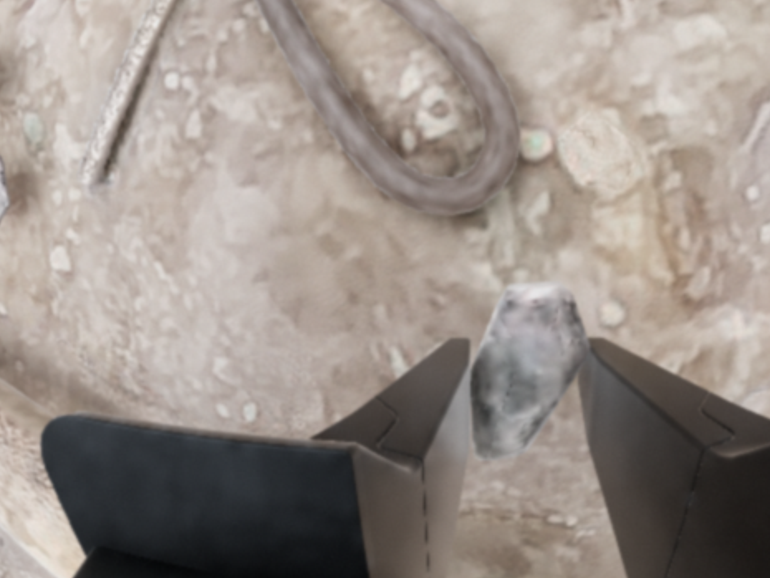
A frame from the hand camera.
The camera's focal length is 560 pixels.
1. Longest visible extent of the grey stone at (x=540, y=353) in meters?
0.035
